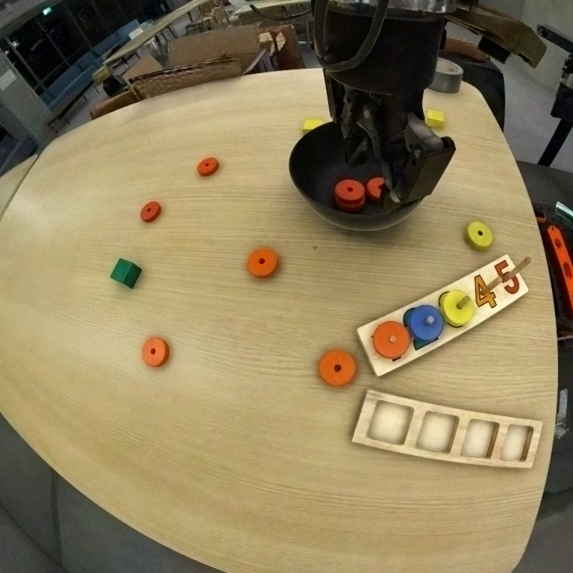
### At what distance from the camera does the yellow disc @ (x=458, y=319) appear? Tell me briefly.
Around 24.6 centimetres.

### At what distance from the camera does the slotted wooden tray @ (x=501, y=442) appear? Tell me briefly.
Around 19.5 centimetres.

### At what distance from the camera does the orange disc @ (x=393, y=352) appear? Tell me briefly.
Around 24.9 centimetres.

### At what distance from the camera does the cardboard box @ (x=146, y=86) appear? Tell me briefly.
Around 58.0 centimetres.

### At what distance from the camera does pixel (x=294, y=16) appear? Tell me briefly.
Around 17.5 centimetres.

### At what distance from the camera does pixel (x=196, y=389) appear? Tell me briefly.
Around 29.3 centimetres.

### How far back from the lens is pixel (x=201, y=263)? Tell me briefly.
Roughly 35.5 centimetres.

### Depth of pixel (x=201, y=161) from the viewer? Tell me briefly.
44.1 centimetres, roughly.

